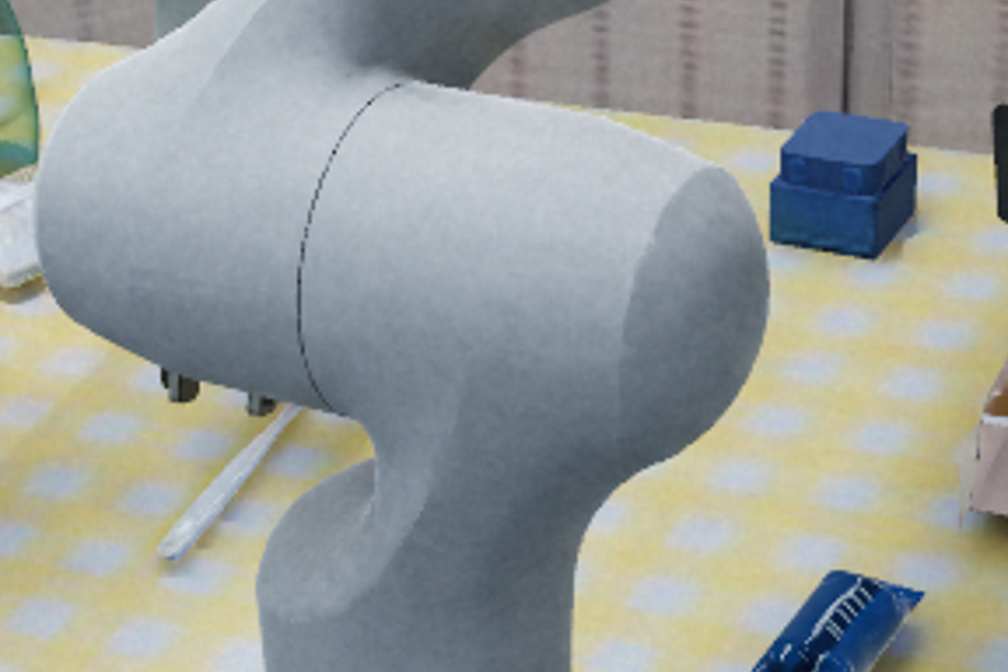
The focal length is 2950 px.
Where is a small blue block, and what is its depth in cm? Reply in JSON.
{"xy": [859, 208], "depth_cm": 163.3}
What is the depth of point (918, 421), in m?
1.51
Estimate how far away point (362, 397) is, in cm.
93.3
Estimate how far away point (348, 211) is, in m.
0.91
